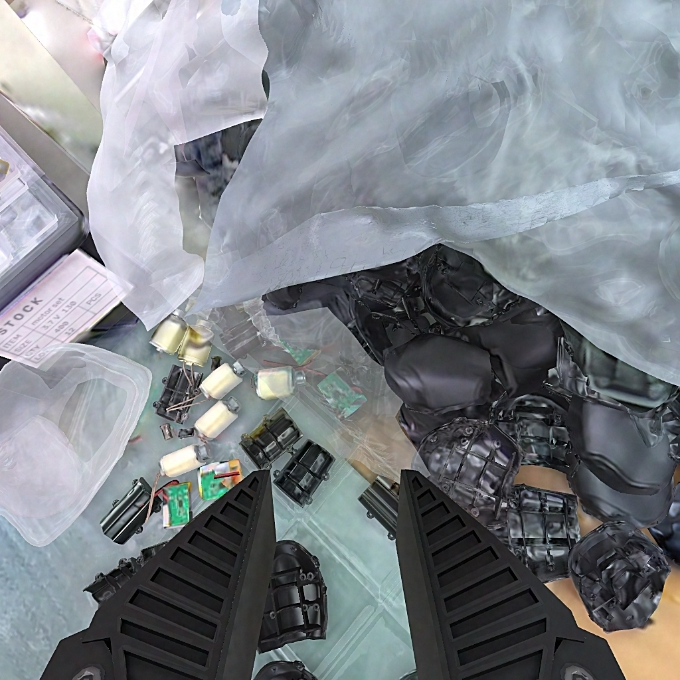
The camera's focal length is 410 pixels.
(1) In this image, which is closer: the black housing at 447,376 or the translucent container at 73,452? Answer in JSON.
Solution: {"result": "black housing"}
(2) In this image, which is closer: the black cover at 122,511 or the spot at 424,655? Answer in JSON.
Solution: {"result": "spot at 424,655"}
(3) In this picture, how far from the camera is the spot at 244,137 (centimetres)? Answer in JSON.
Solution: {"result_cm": 29.5}
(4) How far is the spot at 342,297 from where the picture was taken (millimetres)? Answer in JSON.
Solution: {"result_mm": 285}
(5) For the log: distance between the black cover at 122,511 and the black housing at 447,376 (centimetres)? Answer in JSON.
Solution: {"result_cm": 23.7}
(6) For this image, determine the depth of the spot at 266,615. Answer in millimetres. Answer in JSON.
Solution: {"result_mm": 254}
